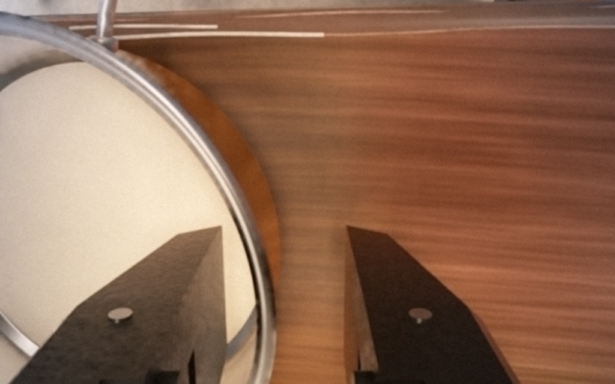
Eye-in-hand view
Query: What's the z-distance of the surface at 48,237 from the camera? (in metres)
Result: 0.138 m
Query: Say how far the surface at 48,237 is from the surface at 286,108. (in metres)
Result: 0.067 m
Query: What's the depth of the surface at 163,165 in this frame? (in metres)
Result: 0.127 m
